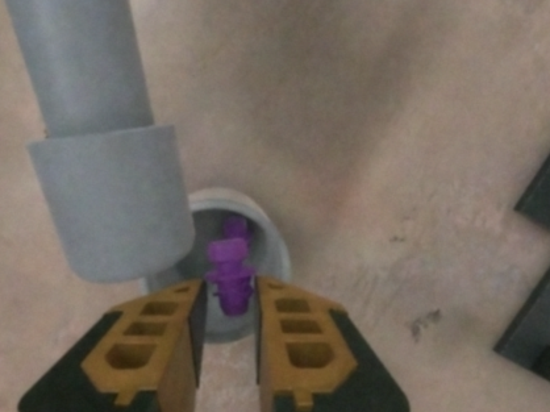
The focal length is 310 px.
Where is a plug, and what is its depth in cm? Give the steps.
Position in the image: (229, 258)
Opposite edges: (230, 239), (230, 315)
Span in pixels = 315 - 239 = 76 px
Real span ≈ 2.9 cm
Depth = focal length * real span / span in pixels = 310 * 2.9 / 76 = 11.8 cm
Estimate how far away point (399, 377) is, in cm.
24.8
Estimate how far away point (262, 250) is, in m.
0.21
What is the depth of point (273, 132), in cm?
21.1
